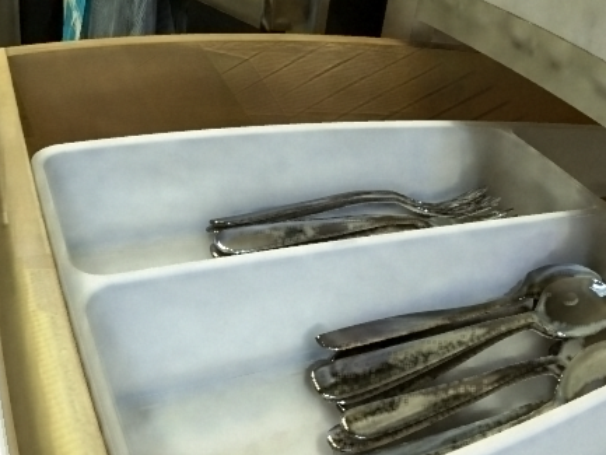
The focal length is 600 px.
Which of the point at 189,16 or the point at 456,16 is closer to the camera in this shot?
the point at 456,16

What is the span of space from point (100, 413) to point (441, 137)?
0.863 feet

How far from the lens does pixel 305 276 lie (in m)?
0.211

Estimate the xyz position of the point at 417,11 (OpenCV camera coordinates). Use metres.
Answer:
(0.076, -0.137, 0.364)

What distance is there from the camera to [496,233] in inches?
9.97

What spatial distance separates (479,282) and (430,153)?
10.4 centimetres

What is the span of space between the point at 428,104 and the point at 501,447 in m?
0.273

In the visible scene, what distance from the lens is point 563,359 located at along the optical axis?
0.804 ft

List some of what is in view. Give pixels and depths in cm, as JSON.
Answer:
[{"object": "cutlery", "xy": [361, 417], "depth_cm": 20.5}]

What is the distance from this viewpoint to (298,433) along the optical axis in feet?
0.660

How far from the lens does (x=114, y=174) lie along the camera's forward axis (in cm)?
25.6

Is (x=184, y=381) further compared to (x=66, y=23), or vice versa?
(x=66, y=23)

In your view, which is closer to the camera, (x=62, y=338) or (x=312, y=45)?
(x=62, y=338)

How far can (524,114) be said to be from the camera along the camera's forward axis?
435mm

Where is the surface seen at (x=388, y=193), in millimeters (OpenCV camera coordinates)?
(48, -19, 334)

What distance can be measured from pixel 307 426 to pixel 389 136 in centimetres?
17.4

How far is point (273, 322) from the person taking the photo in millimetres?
213

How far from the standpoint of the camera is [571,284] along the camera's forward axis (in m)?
0.270
